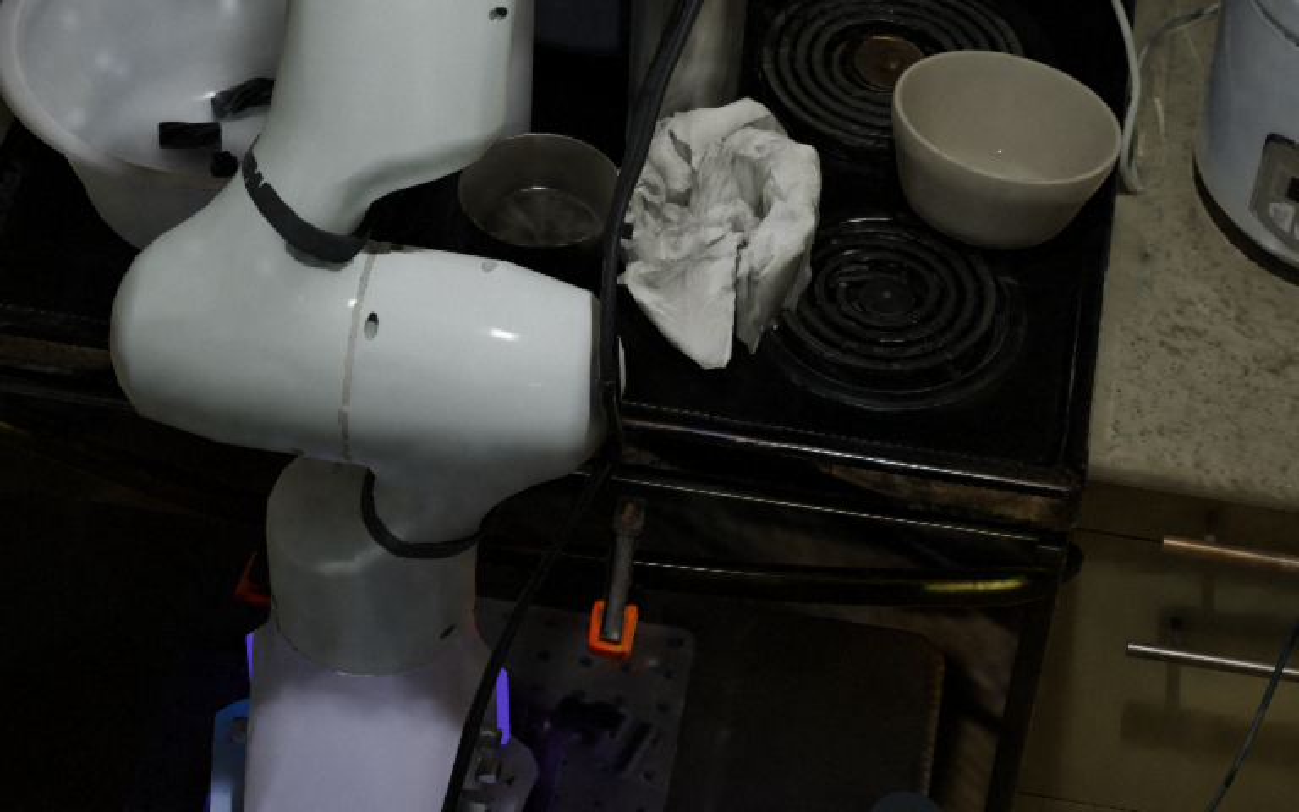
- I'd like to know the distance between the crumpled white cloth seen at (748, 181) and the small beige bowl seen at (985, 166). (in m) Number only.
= 0.20
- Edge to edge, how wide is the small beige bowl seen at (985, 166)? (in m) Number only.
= 0.15
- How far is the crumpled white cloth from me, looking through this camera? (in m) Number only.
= 2.10
